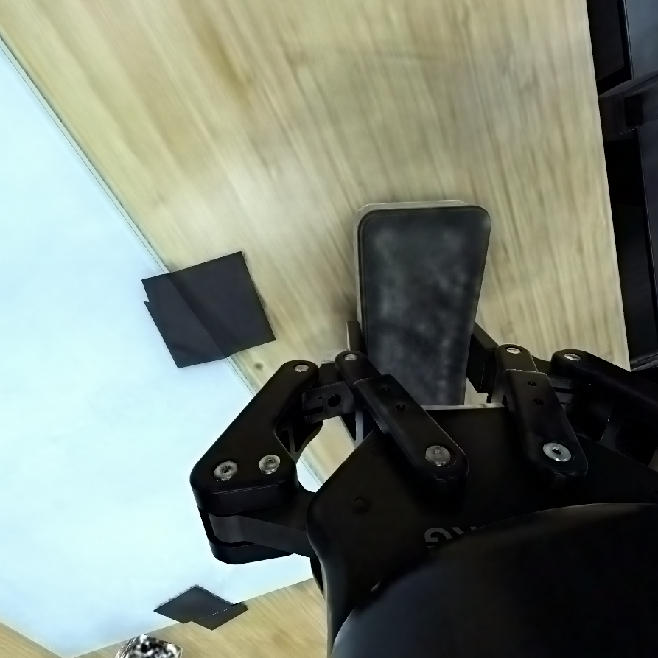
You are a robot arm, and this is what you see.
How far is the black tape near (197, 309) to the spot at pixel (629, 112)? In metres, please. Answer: Roughly 0.219 m
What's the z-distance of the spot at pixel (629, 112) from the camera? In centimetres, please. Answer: Roughly 14.5 cm
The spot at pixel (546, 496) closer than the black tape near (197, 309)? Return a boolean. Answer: True
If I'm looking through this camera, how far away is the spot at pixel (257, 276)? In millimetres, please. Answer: Roughly 163 mm
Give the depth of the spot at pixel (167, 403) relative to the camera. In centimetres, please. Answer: Roughly 18.9 cm
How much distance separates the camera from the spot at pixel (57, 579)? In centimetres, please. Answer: Roughly 25.2 cm
